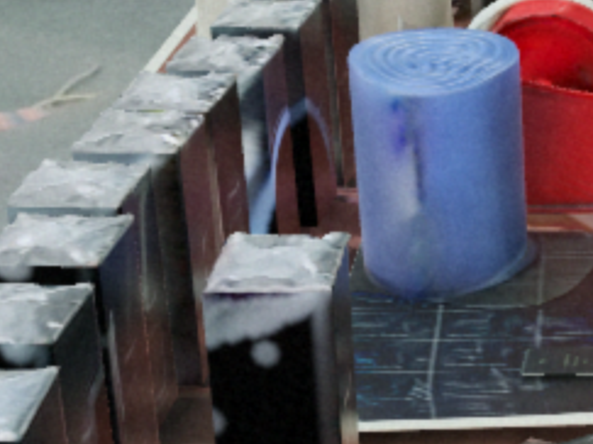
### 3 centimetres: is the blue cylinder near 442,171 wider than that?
Yes.

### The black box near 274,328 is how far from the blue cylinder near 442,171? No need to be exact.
22 centimetres.

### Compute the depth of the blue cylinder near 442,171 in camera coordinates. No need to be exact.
85 centimetres.

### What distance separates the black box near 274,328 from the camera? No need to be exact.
64 centimetres.

